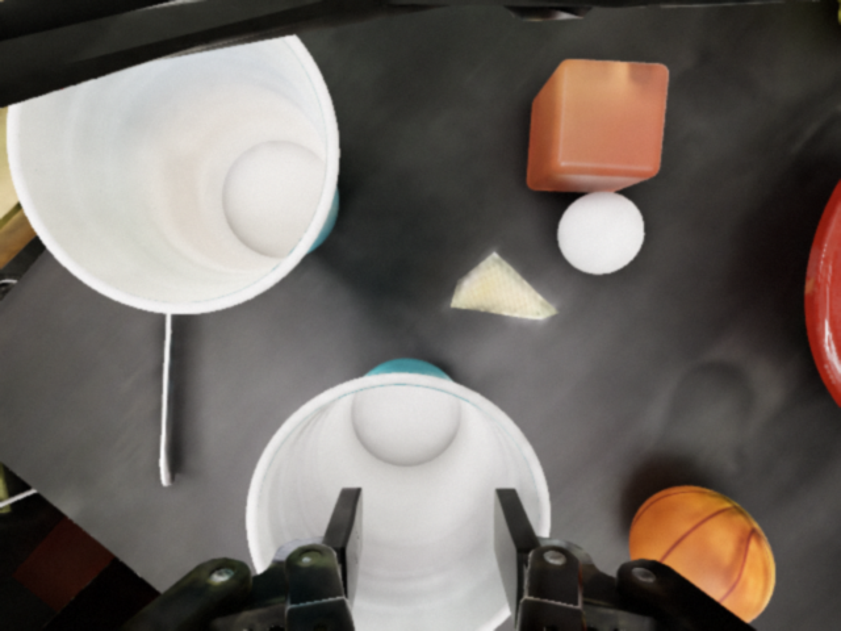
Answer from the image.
[request] Range to the thin utensil? Give it in m.
[reply] 0.255 m
[request] How far forward until the jaws are level with the orange-red block at (610, 104)? Give it in m.
[reply] 0.057 m
[request] Please tell me if, in the camera image, the end effector must shift up or down to be aimed at the white ball at (597, 220).
[reply] Up
